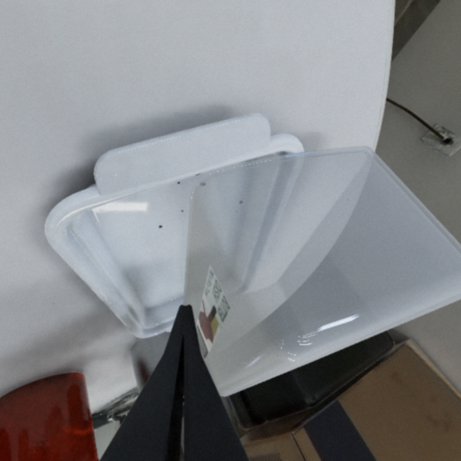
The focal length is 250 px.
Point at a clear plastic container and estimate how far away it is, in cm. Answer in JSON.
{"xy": [346, 249], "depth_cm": 7.3}
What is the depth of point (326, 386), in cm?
65.2
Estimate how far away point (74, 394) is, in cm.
23.2
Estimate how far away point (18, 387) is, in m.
0.216
